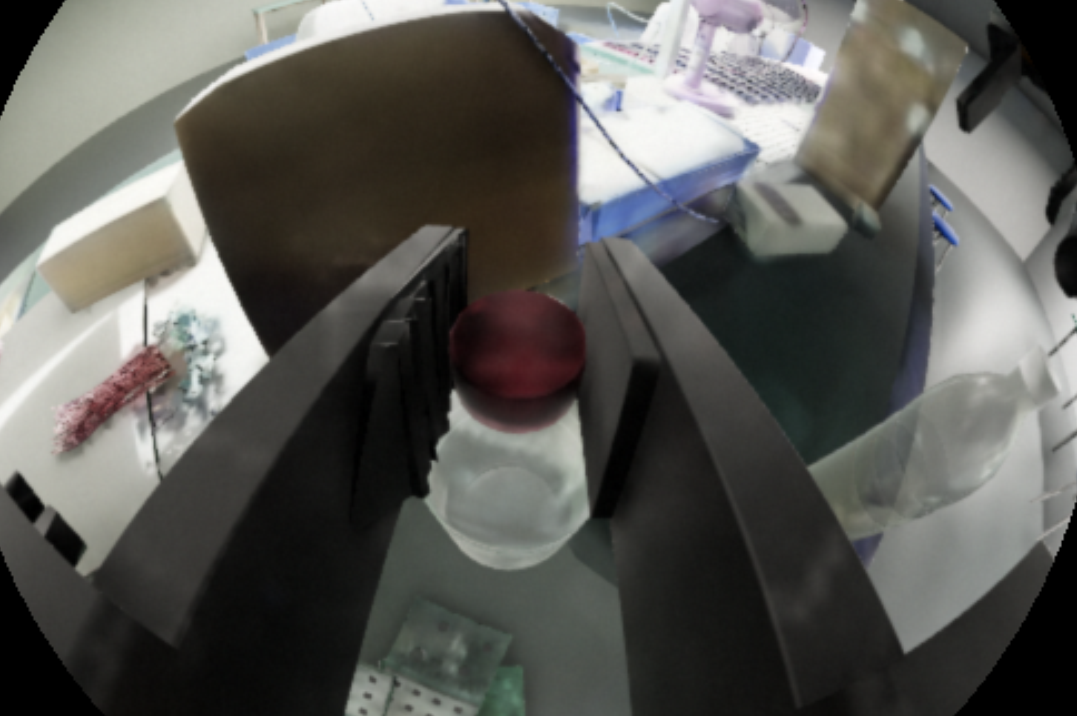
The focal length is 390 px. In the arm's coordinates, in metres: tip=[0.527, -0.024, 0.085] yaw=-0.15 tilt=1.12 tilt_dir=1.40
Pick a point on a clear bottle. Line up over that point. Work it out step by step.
Clear bottle: pixel (880, 465)
Spot straight below the gripper: (518, 333)
Offset right in the image ≈ 0.190 m
Offset up in the image ≈ -0.021 m
Image right, in the arm's axes = (cos(yaw), sin(yaw)) = (cos(-0.15), sin(-0.15)) = (0.989, -0.149)
Image up, in the arm's axes = (-sin(yaw), cos(yaw)) = (0.149, 0.989)
Move = offset right · image right + offset up · image up = 0.190 · (0.989, -0.149) + (-0.021) · (0.149, 0.989) = (0.185, -0.049) m
Goal = tip + move = (0.527, -0.024) + (0.185, -0.049) = (0.712, -0.073) m
Length of the move = √(0.185² + (-0.049)²) = 0.191 m
Lined up to begin with (within 0.02 m)? 0.191 ≥ 0.02, so no
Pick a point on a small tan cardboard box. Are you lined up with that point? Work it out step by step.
Small tan cardboard box: pixel (159, 223)
Spot straight below the gripper: (518, 333)
Offset right in the image ≈ -0.349 m
Offset up in the image ≈ 0.154 m
Image right, in the arm's axes = (cos(yaw), sin(yaw)) = (cos(-0.15), sin(-0.15)) = (0.989, -0.149)
Image up, in the arm's axes = (-sin(yaw), cos(yaw)) = (0.149, 0.989)
Move = offset right · image right + offset up · image up = -0.349 · (0.989, -0.149) + 0.154 · (0.149, 0.989) = (-0.322, 0.204) m
Goal = tip + move = (0.527, -0.024) + (-0.322, 0.204) = (0.205, 0.180) m
Length of the move = √((-0.322)² + 0.204²) = 0.381 m
Lined up (within 0.02 m)? 0.381 ≥ 0.02, so no
